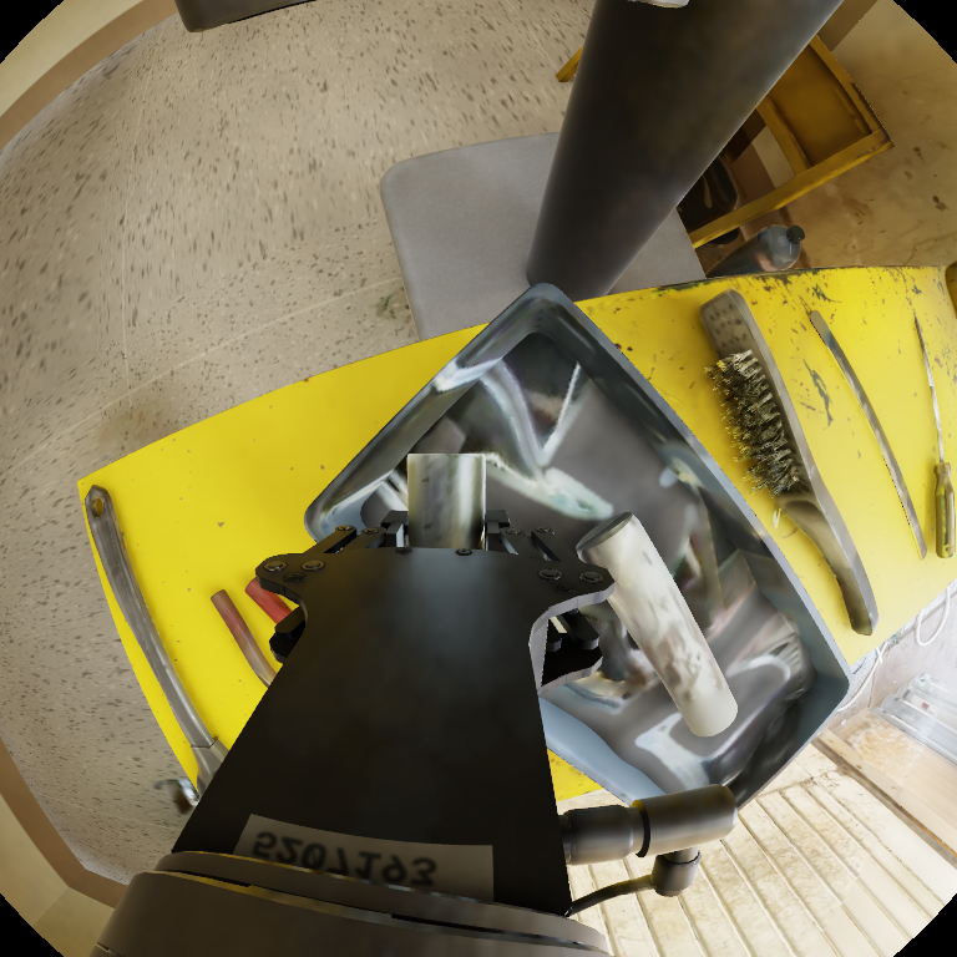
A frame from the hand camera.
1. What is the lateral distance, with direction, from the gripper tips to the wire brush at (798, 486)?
Right 236 millimeters
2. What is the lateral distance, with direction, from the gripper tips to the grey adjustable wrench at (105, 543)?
Left 302 millimeters
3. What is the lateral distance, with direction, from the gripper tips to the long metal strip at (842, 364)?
Right 333 millimeters
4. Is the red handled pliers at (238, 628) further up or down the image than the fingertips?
Down
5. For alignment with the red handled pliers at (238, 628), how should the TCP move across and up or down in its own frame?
Left 163 millimeters; down 109 millimeters
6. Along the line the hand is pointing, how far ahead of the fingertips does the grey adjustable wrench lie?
87 millimeters
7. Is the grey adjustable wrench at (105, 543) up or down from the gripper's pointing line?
Down
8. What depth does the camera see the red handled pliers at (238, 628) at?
272 millimeters
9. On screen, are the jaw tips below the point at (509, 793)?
No
